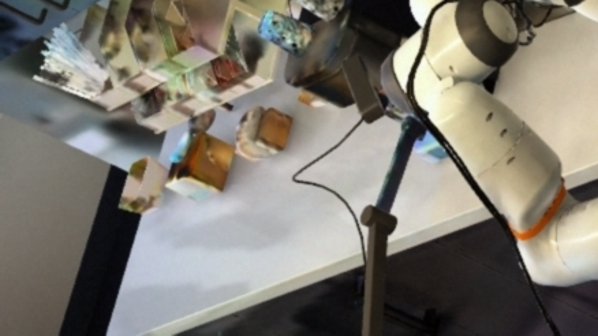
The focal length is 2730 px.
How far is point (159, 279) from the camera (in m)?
5.783
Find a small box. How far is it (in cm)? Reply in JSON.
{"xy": [195, 164], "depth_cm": 567.8}
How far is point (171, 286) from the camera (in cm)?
571.1
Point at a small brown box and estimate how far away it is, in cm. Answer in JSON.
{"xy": [262, 140], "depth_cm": 550.5}
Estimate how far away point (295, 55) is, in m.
4.815
